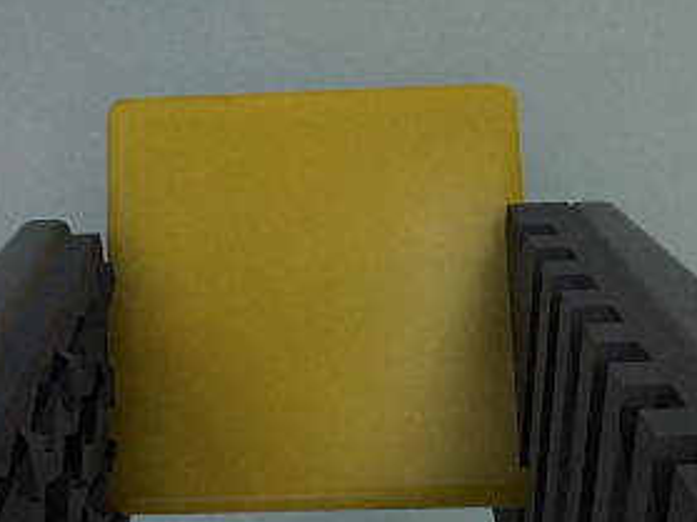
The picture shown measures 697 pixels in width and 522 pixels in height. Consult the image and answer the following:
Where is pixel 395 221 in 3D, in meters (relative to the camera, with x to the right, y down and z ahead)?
(0.003, -0.003, 0.065)

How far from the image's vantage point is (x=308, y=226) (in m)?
0.064

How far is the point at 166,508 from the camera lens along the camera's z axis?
62mm

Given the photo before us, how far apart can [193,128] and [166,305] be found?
12mm

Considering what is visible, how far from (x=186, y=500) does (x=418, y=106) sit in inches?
1.21

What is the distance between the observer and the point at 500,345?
0.064 meters

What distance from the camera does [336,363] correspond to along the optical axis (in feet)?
0.207

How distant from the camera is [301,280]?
0.209ft

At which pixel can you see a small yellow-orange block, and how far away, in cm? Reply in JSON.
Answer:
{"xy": [231, 343], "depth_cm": 6.3}

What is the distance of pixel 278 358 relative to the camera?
0.207 ft

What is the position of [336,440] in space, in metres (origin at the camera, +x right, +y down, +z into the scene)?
(-0.001, 0.012, 0.062)

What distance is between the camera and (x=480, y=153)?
0.066 metres

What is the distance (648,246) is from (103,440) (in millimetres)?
36

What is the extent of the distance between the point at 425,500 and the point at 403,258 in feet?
0.052

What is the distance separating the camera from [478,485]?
0.062m
